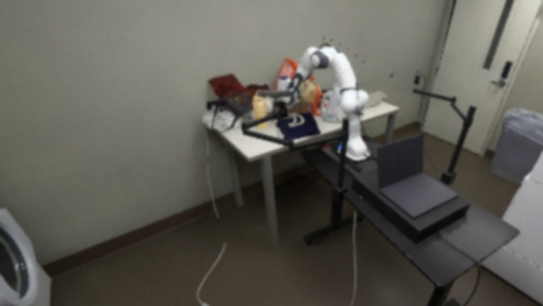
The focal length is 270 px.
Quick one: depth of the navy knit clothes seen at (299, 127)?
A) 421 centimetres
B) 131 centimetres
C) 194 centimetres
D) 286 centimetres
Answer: C
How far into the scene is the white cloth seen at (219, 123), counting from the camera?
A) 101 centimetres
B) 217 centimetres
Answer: B
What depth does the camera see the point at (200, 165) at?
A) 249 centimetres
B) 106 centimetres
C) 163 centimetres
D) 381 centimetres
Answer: A
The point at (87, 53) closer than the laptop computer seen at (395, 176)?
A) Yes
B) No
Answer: B
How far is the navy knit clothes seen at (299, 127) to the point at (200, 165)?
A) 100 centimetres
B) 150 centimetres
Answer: A
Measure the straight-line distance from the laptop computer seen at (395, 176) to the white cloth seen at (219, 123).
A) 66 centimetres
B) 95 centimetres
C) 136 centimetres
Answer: C
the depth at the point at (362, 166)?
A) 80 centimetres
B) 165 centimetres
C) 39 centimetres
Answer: B
